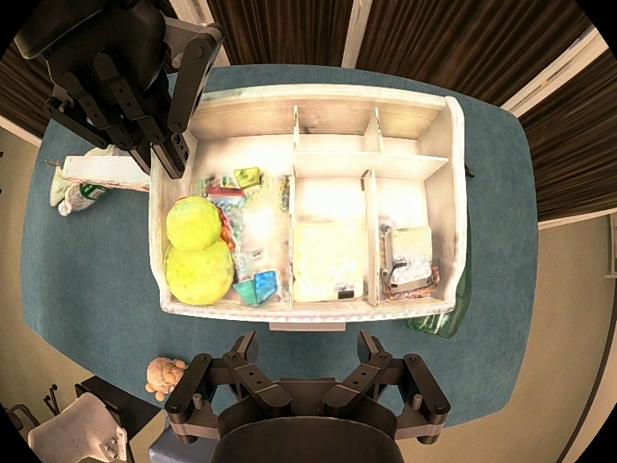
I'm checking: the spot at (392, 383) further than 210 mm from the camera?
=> nope
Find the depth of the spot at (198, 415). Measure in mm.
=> 86 mm
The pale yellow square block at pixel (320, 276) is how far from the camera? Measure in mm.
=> 158 mm
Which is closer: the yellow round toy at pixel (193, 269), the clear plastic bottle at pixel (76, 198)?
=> the yellow round toy
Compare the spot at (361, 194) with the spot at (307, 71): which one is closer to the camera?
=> the spot at (361, 194)
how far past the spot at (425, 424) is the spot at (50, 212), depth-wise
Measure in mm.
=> 298 mm
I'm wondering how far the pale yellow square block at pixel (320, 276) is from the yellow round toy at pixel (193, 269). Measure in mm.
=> 81 mm
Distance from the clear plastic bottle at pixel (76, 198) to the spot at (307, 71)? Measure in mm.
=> 527 mm
